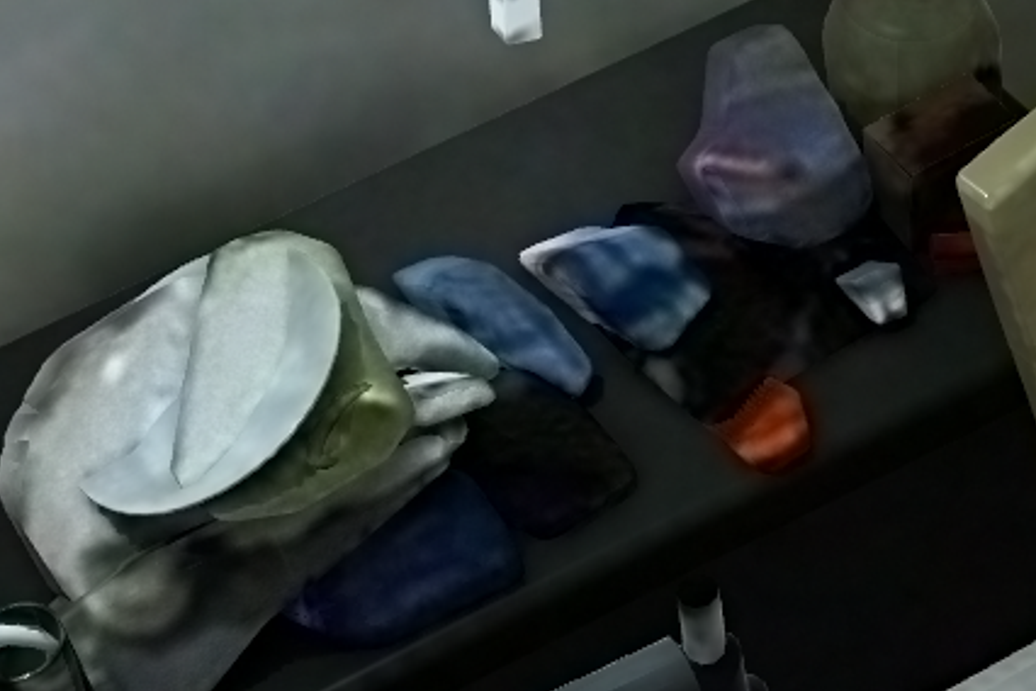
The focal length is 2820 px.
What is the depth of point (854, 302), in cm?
180.3
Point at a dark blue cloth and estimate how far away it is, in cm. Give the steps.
Pixel: (465, 534)
Endpoints: (343, 644), (495, 513)
Span in the image = sqrt((495 - 343)^2 + (644 - 513)^2) = 201 px
Actual span: about 12.1 cm
Distance = focal length * actual span / span in the image = 2820 * 12.1 / 201 = 169.8 cm
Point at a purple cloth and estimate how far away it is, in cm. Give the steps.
Pixel: (767, 144)
Endpoints: (686, 185), (838, 109)
Span in the image = sqrt((838 - 686)^2 + (185 - 109)^2) = 170 px
Actual span: about 11.3 cm
Distance = focal length * actual span / span in the image = 2820 * 11.3 / 170 = 187.4 cm
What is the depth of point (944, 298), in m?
1.81
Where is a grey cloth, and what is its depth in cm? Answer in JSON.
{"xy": [137, 665], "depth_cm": 164.1}
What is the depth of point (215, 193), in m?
1.97
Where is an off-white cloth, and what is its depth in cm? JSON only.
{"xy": [139, 368], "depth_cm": 169.9}
